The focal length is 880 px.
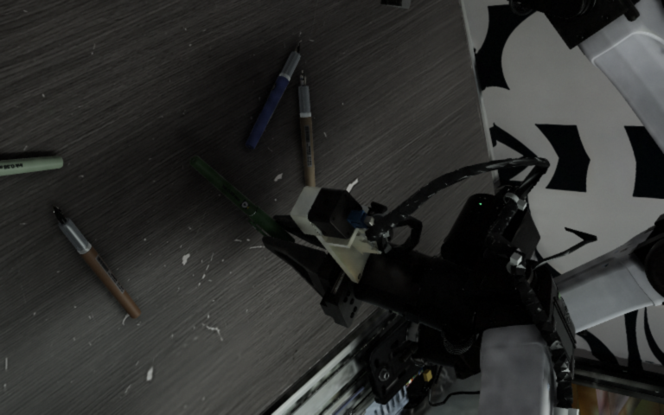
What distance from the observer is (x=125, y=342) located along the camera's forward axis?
751mm

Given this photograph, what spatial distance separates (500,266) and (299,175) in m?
0.273

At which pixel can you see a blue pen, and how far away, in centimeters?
(289,70), 86.3 centimeters

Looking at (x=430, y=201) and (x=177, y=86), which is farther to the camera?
(x=430, y=201)

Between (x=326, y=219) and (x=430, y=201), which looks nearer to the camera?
(x=326, y=219)

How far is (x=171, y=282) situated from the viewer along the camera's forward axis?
0.784m

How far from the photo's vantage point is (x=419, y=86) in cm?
105.0

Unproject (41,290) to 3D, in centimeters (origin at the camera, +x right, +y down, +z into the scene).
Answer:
(-22.6, 6.5, 68.5)

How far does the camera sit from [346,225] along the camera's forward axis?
0.701m

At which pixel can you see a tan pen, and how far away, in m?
[309, 174], 0.900 m

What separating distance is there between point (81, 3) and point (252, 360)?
378mm

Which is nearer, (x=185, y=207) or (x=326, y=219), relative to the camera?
(x=326, y=219)

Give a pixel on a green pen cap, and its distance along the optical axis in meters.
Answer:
(267, 221), 0.807 meters

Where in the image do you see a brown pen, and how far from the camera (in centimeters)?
(113, 283), 72.3 centimeters

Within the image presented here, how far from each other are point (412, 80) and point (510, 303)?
0.420 metres

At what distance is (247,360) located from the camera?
2.840 feet

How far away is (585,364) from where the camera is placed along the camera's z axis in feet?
4.280

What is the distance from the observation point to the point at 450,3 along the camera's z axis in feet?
3.567

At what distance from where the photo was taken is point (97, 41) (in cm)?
70.7

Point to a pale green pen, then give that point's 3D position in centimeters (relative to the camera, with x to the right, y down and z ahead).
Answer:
[18,165], at (-23.1, -3.1, 65.0)

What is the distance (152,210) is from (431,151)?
42.7 centimetres

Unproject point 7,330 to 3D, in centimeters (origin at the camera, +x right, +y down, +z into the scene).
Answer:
(-24.5, 9.3, 66.6)
